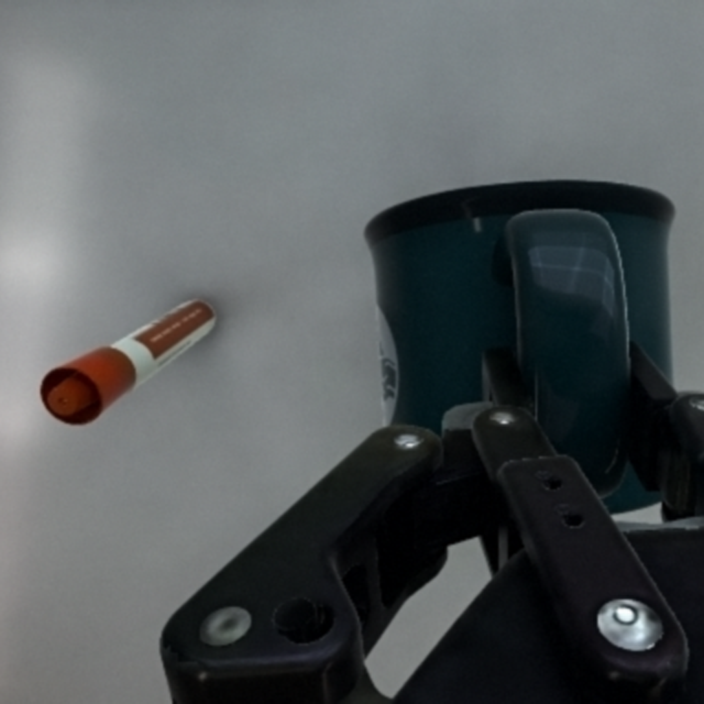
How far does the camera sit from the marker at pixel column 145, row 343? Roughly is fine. 10 inches
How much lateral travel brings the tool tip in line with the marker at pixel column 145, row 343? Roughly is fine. left by 5 inches
